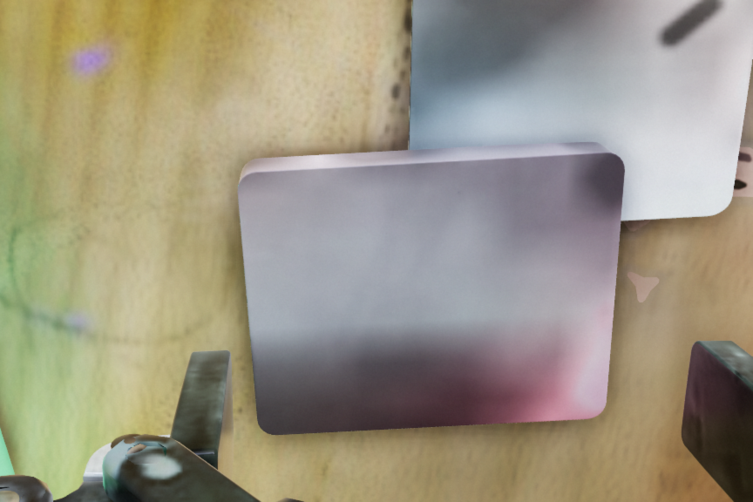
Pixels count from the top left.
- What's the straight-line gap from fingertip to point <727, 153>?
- about 7.1 centimetres
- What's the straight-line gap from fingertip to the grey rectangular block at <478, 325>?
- about 1.3 centimetres
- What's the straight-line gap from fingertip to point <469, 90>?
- about 5.5 centimetres
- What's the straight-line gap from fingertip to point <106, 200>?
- about 7.9 centimetres
